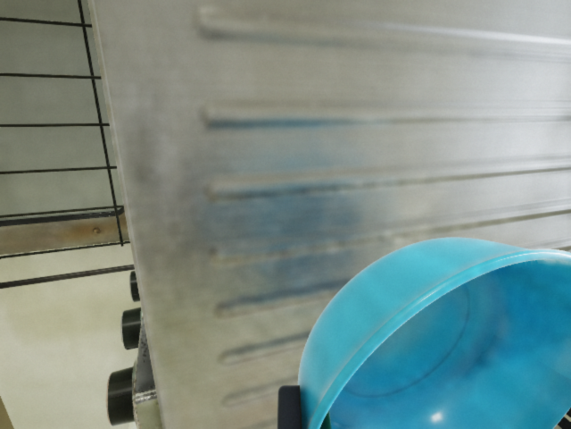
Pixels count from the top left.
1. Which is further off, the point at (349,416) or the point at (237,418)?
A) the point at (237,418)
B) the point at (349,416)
A) the point at (237,418)
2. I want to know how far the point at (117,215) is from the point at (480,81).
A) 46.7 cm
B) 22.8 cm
B) 22.8 cm
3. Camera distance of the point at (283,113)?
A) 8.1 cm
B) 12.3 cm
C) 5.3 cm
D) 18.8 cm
B) 12.3 cm
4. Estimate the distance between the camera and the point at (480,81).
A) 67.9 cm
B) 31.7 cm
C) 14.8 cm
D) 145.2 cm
C) 14.8 cm
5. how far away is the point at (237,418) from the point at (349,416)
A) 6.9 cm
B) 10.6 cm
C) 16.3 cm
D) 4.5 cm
A) 6.9 cm
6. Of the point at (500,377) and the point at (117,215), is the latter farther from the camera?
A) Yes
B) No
A) Yes
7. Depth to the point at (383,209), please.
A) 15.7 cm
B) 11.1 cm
A) 15.7 cm
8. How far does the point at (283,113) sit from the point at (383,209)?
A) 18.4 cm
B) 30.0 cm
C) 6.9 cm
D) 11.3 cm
C) 6.9 cm
